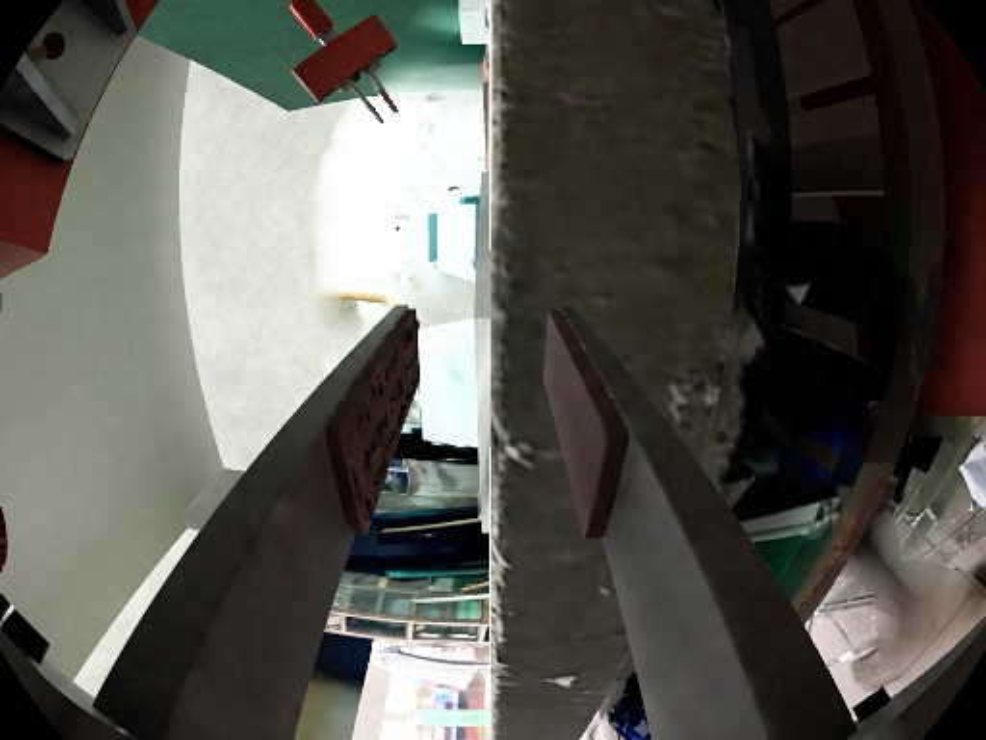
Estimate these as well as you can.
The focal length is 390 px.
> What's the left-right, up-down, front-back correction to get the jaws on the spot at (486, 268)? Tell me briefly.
0.1 cm right, 1.6 cm up and 1.8 cm forward, gripper frame.
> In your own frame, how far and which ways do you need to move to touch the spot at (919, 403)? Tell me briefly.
Head 41.3 cm right, 8.3 cm down and 8.6 cm forward.
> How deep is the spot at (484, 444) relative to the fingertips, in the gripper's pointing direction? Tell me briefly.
1.6 cm more.
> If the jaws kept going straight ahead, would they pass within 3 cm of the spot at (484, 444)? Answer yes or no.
no
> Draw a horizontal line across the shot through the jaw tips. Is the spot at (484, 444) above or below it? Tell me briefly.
The spot at (484, 444) appears below the jaw tips in the shot.
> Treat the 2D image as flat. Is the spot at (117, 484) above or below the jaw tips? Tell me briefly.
The spot at (117, 484) appears below the jaw tips in the 2D image.
